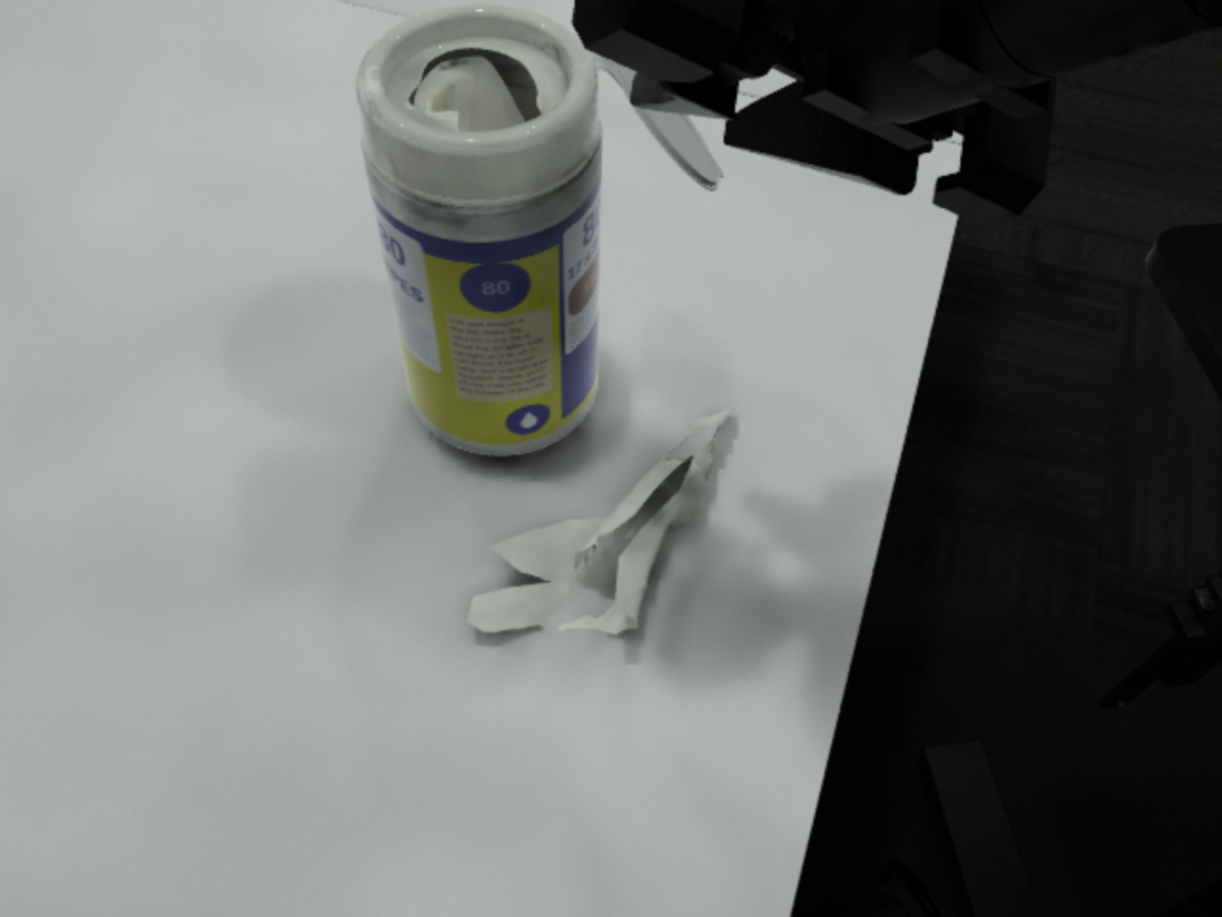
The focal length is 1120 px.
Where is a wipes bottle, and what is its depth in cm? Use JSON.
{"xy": [514, 300], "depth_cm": 52.4}
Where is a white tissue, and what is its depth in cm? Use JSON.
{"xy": [661, 497], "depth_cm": 60.8}
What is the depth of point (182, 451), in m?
0.624
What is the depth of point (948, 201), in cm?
39.7
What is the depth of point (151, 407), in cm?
64.1
